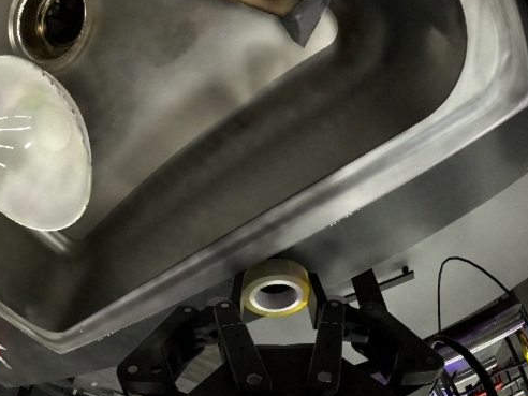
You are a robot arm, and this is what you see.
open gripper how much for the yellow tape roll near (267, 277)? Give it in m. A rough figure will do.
0.04 metres

